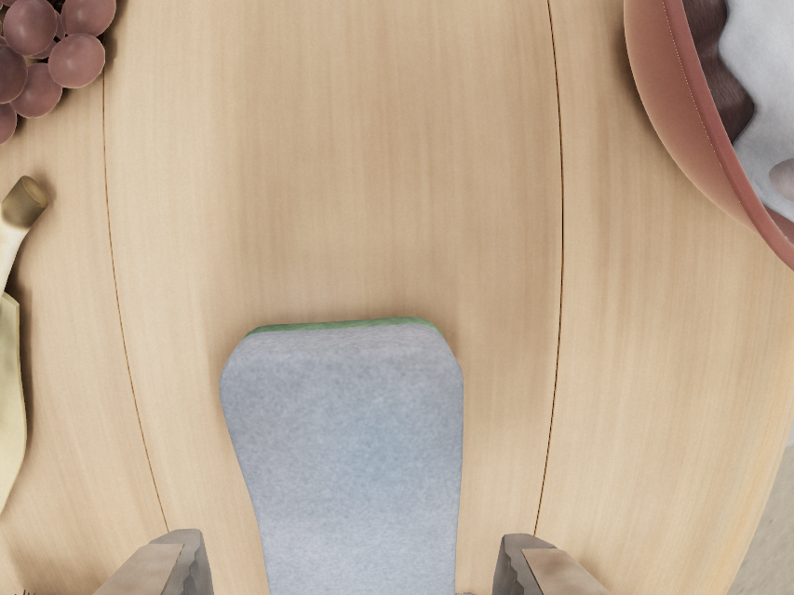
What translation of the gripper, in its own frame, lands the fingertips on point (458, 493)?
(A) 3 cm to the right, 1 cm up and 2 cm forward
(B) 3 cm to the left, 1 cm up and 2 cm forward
(A) 3 cm to the right, 1 cm up and 2 cm forward
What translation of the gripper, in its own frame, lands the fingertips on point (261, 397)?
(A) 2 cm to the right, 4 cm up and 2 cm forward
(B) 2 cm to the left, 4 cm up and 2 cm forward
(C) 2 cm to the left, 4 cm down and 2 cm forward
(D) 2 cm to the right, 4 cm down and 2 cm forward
(B) 2 cm to the left, 4 cm up and 2 cm forward
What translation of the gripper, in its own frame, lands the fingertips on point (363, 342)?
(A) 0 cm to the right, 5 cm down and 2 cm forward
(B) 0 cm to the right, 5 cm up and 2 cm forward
(B) 0 cm to the right, 5 cm up and 2 cm forward
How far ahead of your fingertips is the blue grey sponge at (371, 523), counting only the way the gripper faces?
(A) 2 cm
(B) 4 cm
(A) 2 cm
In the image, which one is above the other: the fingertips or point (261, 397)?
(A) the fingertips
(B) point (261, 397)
(B) point (261, 397)
